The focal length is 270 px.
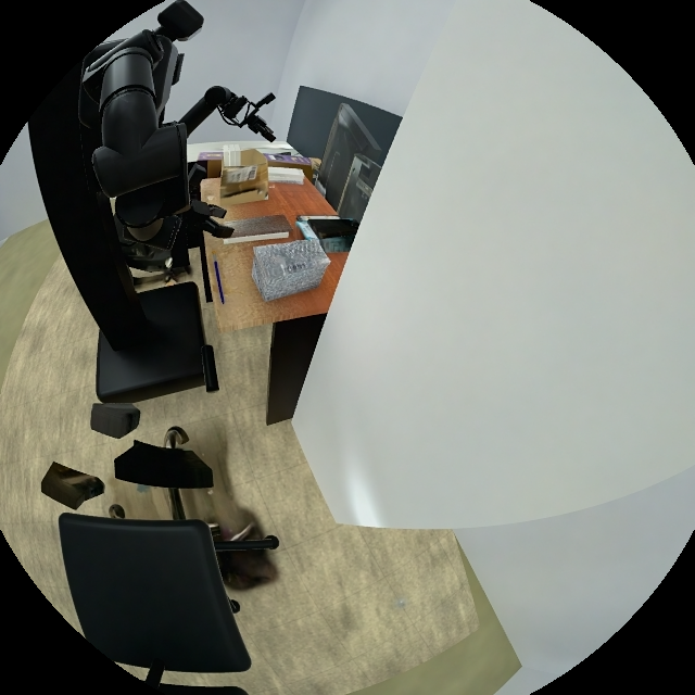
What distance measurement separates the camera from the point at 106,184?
7.25 inches

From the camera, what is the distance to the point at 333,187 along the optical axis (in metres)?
0.911

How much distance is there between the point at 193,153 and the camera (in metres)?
1.102

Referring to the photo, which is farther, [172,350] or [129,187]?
[172,350]

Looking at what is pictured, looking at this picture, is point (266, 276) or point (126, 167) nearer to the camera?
point (126, 167)

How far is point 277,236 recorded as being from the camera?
0.692 m

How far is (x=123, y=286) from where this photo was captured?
70.7 cm

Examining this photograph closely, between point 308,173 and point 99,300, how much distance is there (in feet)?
3.338

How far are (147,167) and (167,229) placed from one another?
9.76 inches

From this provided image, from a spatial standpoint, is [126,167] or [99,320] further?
[99,320]

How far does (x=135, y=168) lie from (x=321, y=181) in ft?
3.040

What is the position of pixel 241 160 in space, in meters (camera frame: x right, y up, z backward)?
(-0.372, 0.658, -0.739)

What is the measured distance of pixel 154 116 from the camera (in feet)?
0.601

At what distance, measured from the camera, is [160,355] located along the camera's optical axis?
958mm

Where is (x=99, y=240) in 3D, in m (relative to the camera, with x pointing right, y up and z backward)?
(-0.744, 0.321, -0.520)

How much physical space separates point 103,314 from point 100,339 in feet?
0.969

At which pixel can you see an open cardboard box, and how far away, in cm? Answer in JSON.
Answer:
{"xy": [249, 181], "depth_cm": 71.2}

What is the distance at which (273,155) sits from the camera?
986 mm
